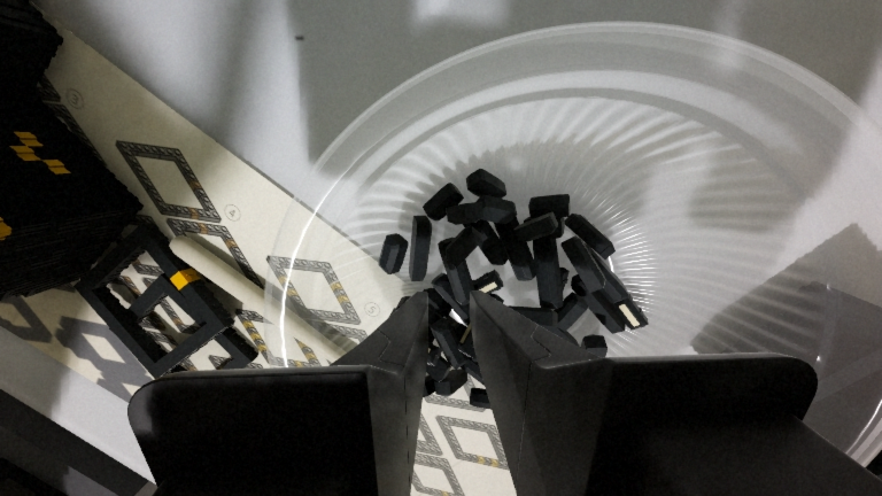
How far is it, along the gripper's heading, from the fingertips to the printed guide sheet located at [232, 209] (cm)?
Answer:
4.6 cm.
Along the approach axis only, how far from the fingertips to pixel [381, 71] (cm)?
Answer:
3.6 cm.
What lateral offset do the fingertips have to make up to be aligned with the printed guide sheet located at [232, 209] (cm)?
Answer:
9.8 cm to the left.
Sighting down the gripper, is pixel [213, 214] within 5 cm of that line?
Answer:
No.
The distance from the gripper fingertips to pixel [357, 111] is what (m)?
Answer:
0.086 m.
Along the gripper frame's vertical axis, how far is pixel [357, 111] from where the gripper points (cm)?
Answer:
6.9 cm up.
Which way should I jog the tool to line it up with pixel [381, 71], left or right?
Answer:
Left.
